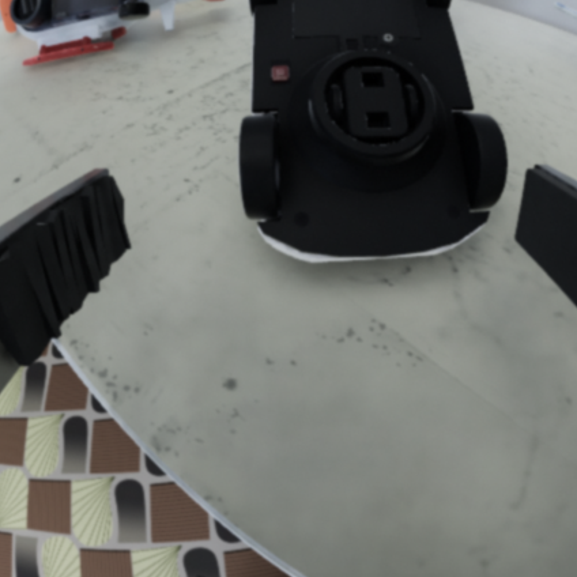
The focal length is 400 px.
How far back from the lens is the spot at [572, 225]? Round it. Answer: 0.06 m.
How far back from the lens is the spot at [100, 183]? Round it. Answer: 0.08 m.
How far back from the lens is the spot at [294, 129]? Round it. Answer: 0.11 m.
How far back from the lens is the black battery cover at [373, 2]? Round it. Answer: 0.11 m.
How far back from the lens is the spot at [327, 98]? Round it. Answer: 0.11 m.
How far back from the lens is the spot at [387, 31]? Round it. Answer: 0.11 m.
